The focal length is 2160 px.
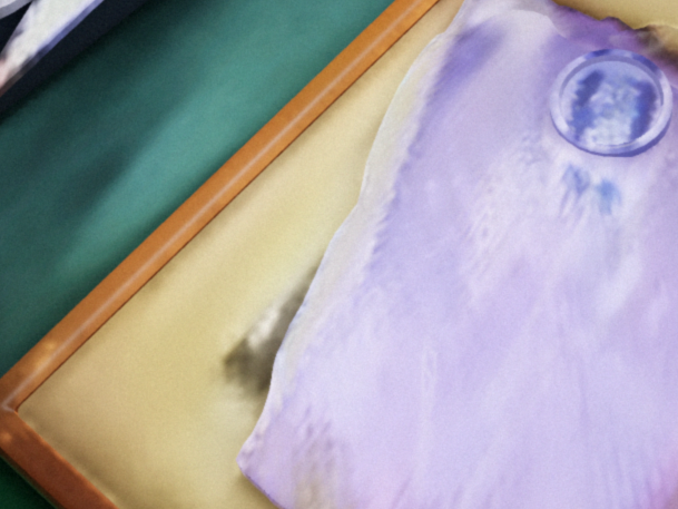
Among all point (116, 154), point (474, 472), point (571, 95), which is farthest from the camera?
point (116, 154)

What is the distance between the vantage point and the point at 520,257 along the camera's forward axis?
715 mm

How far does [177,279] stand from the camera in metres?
0.749

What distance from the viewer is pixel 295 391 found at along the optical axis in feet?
2.345

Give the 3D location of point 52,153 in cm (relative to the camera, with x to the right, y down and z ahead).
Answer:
(-10.6, -3.7, 79.4)

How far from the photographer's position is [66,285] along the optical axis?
768mm

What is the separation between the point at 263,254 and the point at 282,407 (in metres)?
0.063

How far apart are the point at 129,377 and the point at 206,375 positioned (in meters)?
0.027

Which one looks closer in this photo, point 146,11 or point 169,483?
point 169,483

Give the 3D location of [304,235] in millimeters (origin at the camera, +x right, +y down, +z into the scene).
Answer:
(-12, -7, 751)

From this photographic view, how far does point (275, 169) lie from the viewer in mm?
764

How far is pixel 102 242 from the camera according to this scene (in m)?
0.775

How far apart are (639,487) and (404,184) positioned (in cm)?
13.3

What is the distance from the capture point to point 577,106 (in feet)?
2.413

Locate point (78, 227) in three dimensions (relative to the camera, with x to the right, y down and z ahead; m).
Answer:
(-0.094, -0.010, 0.779)

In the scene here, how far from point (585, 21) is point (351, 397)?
16.5 cm

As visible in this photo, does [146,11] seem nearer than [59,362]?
No

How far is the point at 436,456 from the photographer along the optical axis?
694mm

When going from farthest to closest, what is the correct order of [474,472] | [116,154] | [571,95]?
[116,154], [571,95], [474,472]

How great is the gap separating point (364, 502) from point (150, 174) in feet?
0.532

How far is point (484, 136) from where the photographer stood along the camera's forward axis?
740mm

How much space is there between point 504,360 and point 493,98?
0.099 meters
